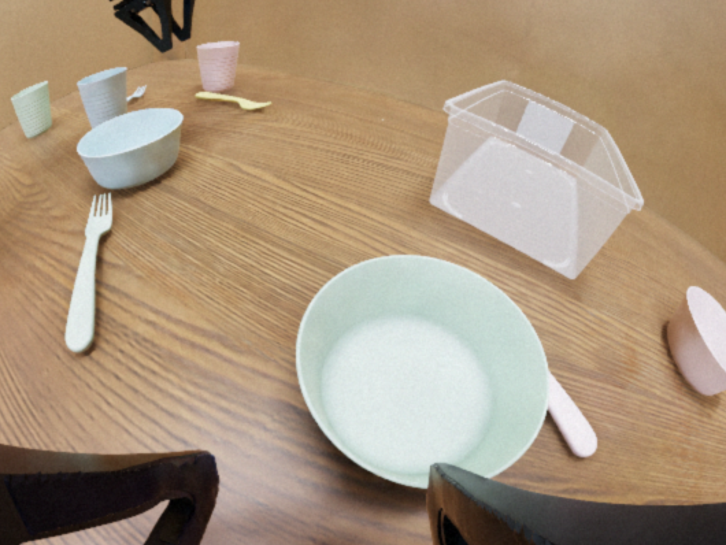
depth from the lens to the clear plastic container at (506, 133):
20.7 cm.
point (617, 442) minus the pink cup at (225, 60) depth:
-27.1 cm.
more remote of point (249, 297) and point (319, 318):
Point (249, 297).
